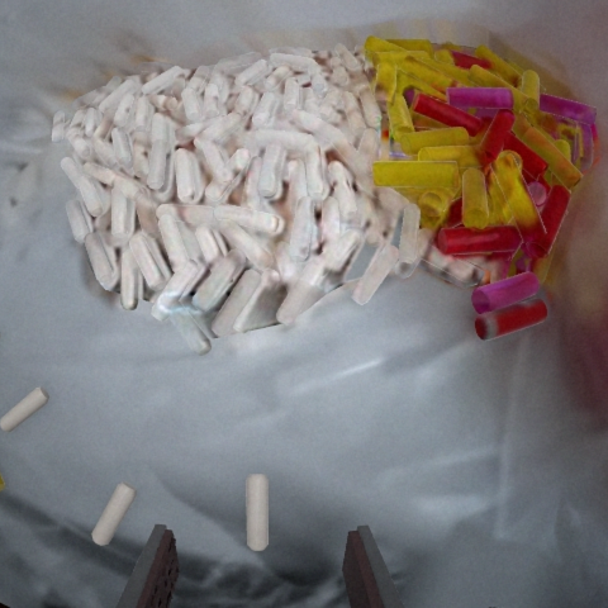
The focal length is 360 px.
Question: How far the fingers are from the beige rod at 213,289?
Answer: Around 107 millimeters, I'd say.

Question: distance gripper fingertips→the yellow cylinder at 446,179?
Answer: 177 millimeters, roughly.

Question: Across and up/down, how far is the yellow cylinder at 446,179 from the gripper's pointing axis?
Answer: To line the gripper up with the yellow cylinder at 446,179 in its own frame, it should move 90 millimeters to the right and 132 millimeters up.

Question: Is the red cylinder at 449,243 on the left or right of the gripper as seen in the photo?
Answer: The answer is right.

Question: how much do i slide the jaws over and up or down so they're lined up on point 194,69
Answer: You'd go 53 millimeters to the left and 238 millimeters up.

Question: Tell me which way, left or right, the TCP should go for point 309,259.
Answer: Right.

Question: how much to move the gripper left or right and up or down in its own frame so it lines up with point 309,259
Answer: Aligning the claw with point 309,259 in the gripper frame takes 23 millimeters to the right and 90 millimeters up.

